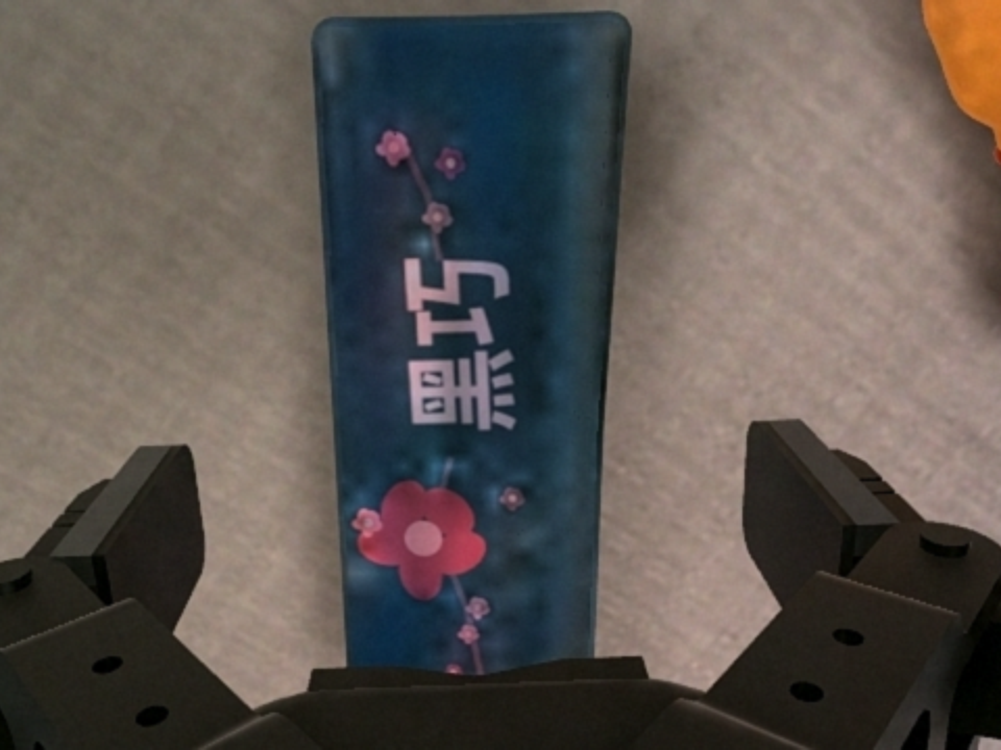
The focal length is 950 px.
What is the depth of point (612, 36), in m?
0.164
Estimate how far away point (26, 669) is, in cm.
7.9
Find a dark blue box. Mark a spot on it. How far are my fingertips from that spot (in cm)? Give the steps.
Where the fingertips would meet: at (470, 473), depth ≈ 15.4 cm
Dark blue box: at (497, 401), depth ≈ 18.6 cm
Forward = object depth - fingertip depth = 18.6 - 15.4 = 3.2 cm
Right of the fingertips ≈ 0.6 cm
Down from the fingertips ≈ -1.1 cm
Distance = √(forward² + right² + down²) = √(3.2² + 0.6² + (-1.1)²) = 3.4 cm
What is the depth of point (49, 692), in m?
0.076
